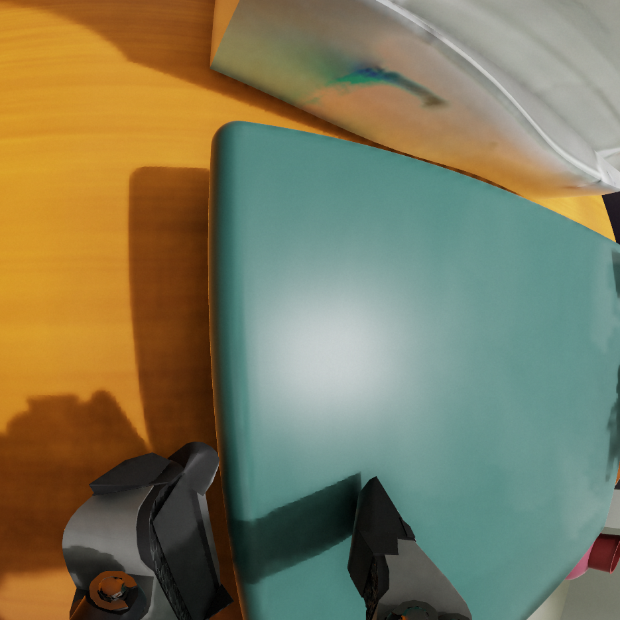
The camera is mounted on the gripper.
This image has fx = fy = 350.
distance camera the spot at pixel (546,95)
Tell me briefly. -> About 13.7 centimeters.
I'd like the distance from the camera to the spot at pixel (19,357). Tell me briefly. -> The camera is 9.4 centimeters from the spot at pixel (19,357).
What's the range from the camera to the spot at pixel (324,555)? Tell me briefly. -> 9.2 centimeters or so.
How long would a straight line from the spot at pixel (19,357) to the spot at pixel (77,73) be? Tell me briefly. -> About 13.7 centimeters, straight-line.
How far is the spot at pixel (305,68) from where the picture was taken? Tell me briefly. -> Approximately 13.2 centimeters.
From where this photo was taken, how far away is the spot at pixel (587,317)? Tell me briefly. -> Maybe 18.5 centimeters.
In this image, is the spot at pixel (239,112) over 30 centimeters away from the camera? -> Nope
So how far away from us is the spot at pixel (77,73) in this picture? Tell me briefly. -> Roughly 11.7 centimeters from the viewpoint.
